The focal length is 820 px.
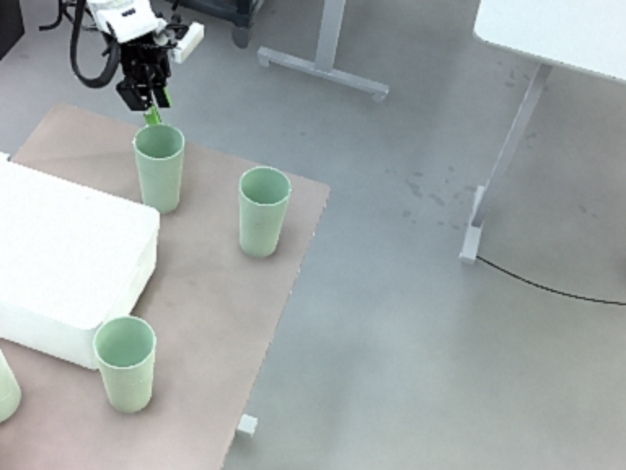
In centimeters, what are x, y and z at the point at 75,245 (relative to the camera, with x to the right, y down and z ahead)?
(-42.4, 1.9, 144.7)

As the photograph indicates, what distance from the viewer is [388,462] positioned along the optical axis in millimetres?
2240

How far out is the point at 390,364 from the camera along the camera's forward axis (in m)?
2.43

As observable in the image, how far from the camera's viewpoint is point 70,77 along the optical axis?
3013 millimetres

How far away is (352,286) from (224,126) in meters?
0.80

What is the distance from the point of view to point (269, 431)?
2.25 metres

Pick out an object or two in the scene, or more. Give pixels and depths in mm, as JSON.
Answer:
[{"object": "green cup", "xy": [163, 175], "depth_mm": 1425}]

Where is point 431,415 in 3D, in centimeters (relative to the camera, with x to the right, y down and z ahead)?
(33.6, 51.3, 234.7)

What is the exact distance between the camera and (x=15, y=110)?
2.87m

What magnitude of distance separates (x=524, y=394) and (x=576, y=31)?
1.04m

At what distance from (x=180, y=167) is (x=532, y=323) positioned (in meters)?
1.52

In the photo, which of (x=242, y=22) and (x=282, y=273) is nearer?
(x=282, y=273)

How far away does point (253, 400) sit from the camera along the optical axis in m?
2.30

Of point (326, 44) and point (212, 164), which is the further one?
point (326, 44)

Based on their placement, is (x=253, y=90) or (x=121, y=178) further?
(x=253, y=90)

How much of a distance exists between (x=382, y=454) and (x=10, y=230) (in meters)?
1.25

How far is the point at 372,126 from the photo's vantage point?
305.5 cm

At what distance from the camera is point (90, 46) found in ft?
10.28
